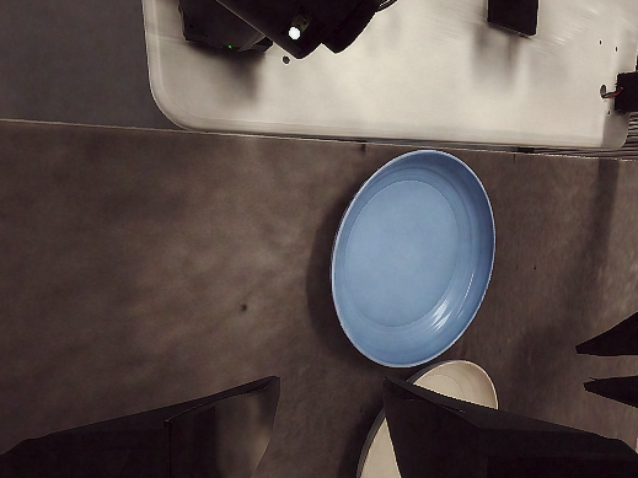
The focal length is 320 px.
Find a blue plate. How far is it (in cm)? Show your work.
Location: (382, 267)
Opposite edges: (377, 363), (447, 153)
Size in the image = sqrt((447 - 377)^2 + (363 - 153)^2) = 221 px
True size ≈ 19.9 cm
Depth = focal length * true size / size in the image = 320 * 19.9 / 221 = 28.8 cm
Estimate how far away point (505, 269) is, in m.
0.40
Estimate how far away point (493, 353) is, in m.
0.41
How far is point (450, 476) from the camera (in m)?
0.07
